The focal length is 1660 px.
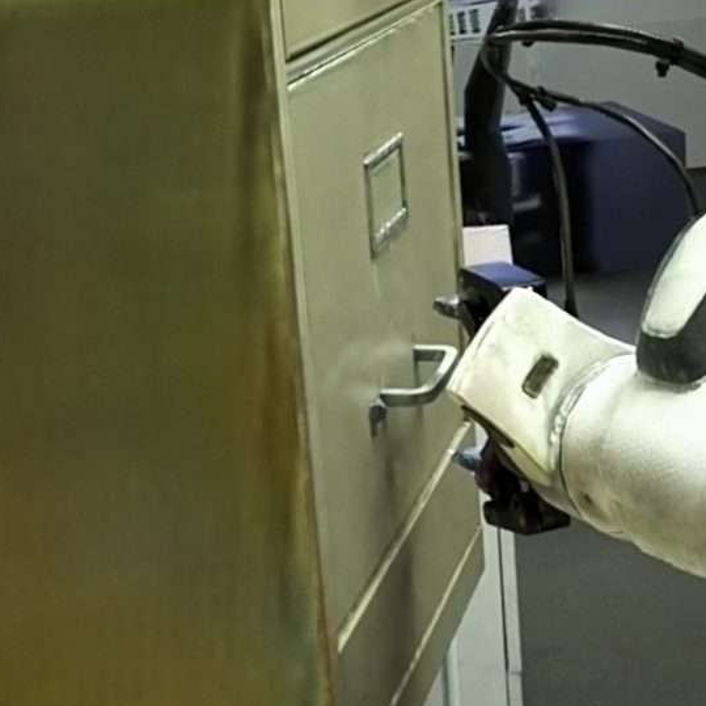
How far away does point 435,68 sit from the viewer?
3.700 ft

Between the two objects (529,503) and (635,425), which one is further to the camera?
(529,503)

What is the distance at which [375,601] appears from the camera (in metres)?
0.98

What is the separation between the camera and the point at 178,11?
0.80 meters

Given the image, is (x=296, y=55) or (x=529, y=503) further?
(x=529, y=503)

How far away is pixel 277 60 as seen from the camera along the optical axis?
0.80 meters

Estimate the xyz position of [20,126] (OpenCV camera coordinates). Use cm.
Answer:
(-17.1, -11.6, 84.2)

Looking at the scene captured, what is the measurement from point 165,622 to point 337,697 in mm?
101

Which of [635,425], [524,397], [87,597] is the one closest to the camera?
[635,425]

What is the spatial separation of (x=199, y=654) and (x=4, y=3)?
1.195ft

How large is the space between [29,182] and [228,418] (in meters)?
0.16

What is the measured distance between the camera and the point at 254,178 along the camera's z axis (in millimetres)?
817

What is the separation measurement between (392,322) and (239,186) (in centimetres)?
22.7

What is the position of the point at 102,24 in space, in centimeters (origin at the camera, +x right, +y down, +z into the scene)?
(-12.4, -16.3, 81.3)

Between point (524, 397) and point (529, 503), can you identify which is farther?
point (529, 503)

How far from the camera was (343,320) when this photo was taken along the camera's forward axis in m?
0.92

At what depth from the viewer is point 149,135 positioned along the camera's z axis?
2.706ft

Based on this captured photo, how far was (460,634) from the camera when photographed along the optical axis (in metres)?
2.10

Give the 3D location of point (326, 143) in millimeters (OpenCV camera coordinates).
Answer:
(-14, -112, 884)

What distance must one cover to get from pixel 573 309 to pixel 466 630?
1292mm

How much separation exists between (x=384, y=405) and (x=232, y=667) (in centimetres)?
17.8

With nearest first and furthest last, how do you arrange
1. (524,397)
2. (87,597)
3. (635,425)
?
(635,425)
(524,397)
(87,597)

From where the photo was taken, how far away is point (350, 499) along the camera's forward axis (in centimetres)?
93.9
